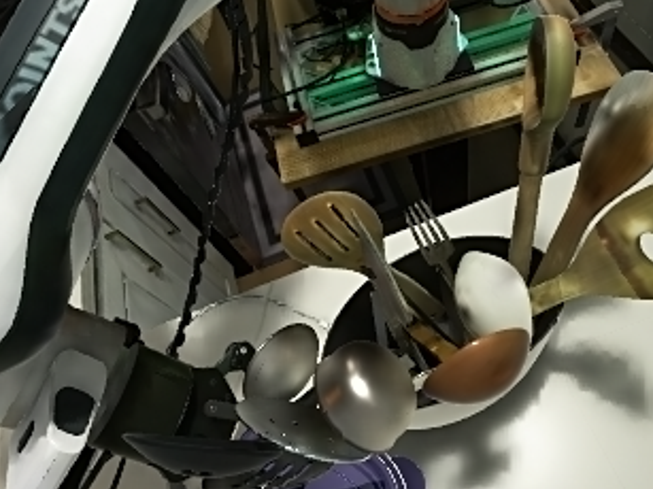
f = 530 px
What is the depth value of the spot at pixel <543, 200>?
Looks like 23.9 inches.
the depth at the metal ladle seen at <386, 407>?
It's about 11.4 inches away.
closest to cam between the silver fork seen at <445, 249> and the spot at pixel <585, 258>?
Pretty sure it's the spot at pixel <585, 258>.
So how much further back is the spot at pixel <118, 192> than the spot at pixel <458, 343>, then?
About 17.1 inches.
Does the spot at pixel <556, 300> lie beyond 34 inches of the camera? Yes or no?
No
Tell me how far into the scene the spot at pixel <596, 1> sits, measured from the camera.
About 65.5 inches.
